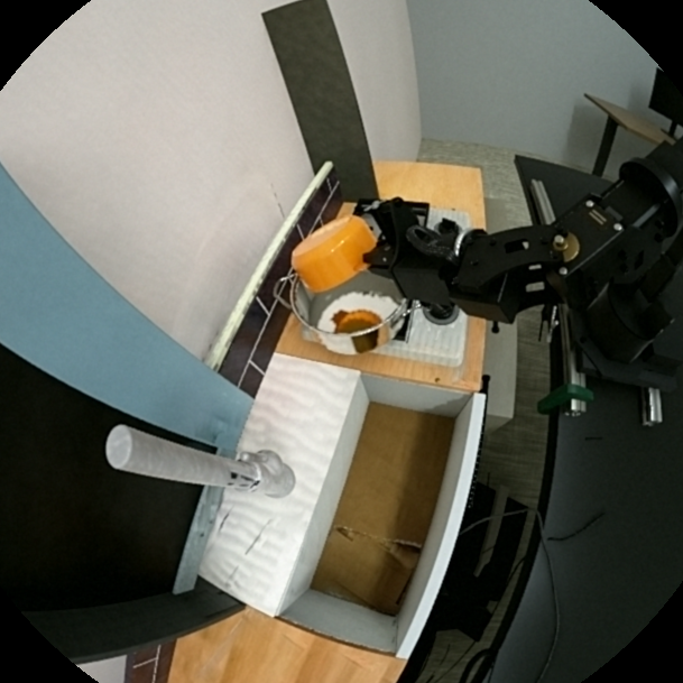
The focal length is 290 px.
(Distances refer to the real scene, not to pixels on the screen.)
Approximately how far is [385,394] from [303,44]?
1.886 ft

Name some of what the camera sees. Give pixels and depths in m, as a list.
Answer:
- orange pot (333,254): 0.252 m

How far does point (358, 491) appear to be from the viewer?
0.427 metres

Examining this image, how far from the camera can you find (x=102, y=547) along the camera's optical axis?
0.134 m

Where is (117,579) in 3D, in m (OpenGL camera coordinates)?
(-0.200, -0.214, -0.139)

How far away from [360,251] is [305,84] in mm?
357

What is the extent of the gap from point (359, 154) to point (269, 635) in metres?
0.750

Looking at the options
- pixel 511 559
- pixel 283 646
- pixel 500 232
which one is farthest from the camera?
pixel 511 559

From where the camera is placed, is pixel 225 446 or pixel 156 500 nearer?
pixel 156 500

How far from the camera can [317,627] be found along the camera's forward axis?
0.237 meters

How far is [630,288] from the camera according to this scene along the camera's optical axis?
0.228 metres

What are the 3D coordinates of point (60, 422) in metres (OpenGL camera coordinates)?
(-0.178, -0.052, -0.116)

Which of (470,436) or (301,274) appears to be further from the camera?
(470,436)

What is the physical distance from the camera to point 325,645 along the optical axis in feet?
0.681

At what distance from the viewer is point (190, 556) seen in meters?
0.230

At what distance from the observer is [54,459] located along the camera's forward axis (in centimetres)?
10.9

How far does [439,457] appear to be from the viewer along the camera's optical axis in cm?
42.8

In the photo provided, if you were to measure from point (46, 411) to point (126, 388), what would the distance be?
0.064 meters
